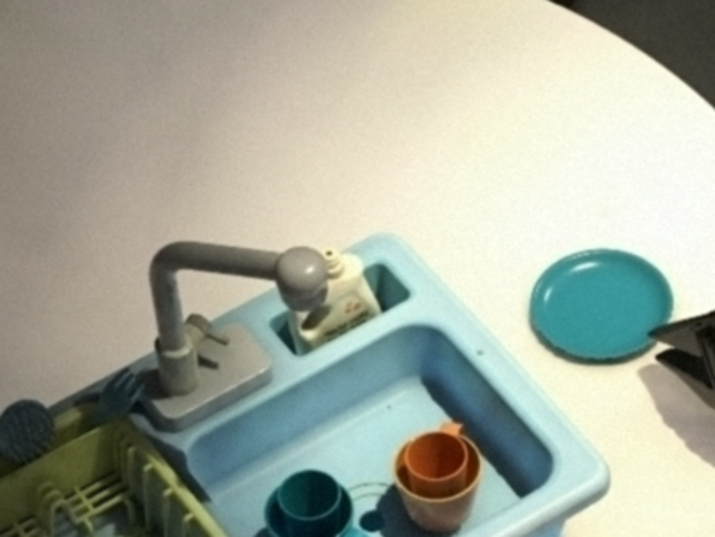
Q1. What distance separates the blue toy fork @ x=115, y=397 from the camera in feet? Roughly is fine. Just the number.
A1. 8

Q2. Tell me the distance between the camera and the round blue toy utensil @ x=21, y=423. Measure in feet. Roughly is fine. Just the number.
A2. 8

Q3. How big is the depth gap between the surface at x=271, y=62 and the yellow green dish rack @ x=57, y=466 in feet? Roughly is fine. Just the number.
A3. 1

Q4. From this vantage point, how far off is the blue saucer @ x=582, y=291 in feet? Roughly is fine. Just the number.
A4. 8

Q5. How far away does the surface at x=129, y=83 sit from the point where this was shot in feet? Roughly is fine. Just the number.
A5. 9

